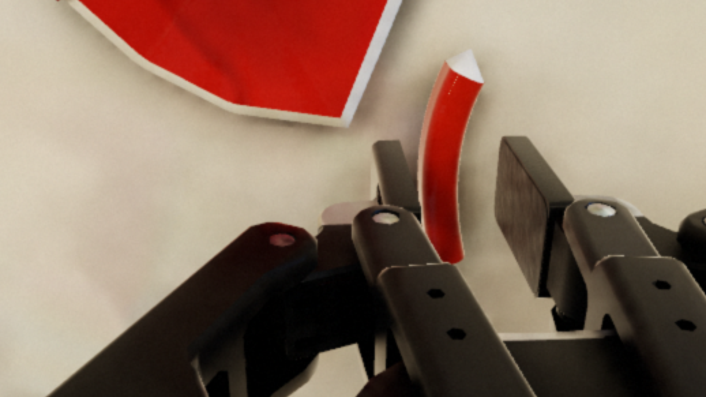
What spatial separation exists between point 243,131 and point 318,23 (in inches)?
1.40

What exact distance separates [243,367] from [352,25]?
0.280 ft

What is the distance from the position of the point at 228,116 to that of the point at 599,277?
0.341 feet

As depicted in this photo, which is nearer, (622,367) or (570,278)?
(622,367)

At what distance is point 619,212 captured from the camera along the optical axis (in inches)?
4.96

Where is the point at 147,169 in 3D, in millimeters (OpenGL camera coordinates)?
(-53, 7, -184)

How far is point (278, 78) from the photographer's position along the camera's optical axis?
0.167 m

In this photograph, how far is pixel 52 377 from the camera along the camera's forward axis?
0.209m

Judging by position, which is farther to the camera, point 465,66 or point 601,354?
point 465,66

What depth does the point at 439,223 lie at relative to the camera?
7.04 inches

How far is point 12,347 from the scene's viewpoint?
0.669ft

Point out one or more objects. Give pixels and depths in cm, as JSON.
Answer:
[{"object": "small red mug shard", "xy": [432, 160], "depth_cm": 17.2}]

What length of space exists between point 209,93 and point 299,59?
0.023 meters

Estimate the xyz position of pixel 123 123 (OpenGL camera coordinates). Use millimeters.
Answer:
(-58, 19, -178)

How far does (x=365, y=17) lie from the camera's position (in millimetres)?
159

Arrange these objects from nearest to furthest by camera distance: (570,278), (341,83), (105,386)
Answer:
(105,386) < (570,278) < (341,83)

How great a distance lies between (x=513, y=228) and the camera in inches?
6.29

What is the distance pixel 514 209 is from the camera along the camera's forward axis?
158 mm
